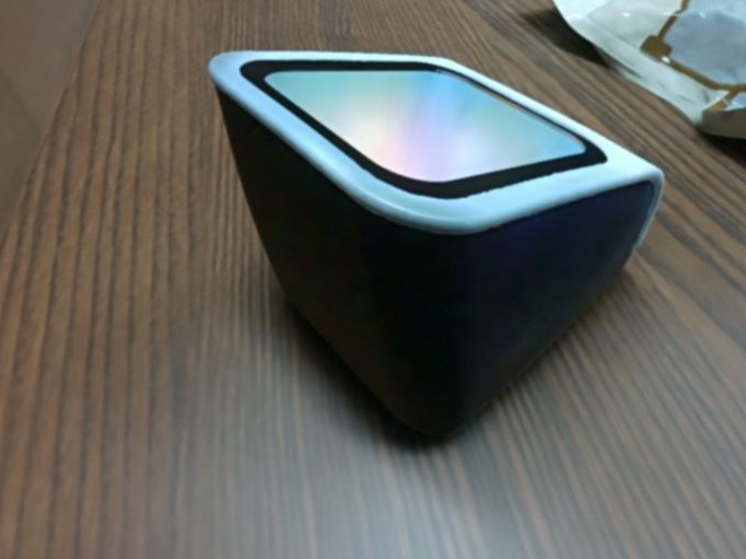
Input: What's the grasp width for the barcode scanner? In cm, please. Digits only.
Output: 11
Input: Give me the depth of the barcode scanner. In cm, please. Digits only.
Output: 17
